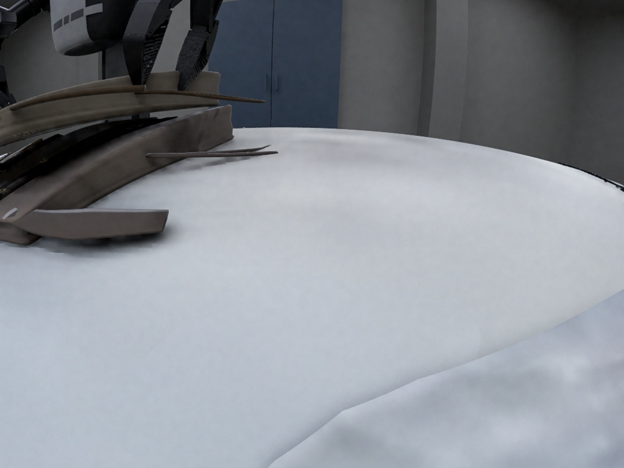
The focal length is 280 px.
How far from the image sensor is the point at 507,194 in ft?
0.684

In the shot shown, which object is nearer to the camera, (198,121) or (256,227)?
(256,227)

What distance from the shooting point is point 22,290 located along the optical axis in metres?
0.070

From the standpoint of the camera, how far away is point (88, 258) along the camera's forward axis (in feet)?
0.318

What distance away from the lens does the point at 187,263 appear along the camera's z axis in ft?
0.329

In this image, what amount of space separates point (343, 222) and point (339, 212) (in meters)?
0.012

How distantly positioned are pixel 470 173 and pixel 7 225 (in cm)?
40.6

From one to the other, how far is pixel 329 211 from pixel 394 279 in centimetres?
6.4

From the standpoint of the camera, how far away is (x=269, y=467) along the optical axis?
0.035 metres

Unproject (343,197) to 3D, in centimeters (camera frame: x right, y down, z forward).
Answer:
(2.0, -2.3, 17.2)

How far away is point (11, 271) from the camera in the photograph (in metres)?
0.079

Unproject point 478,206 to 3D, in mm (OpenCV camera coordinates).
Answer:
(119, -19, 172)

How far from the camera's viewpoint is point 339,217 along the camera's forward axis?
14.4 cm

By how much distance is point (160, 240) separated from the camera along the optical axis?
115mm

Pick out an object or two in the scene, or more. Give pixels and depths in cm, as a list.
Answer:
- folded brown bag (57,113): 11.8 cm

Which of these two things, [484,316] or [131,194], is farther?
[131,194]

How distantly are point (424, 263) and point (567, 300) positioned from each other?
0.070m

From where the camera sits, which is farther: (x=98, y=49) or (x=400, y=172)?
(x=98, y=49)
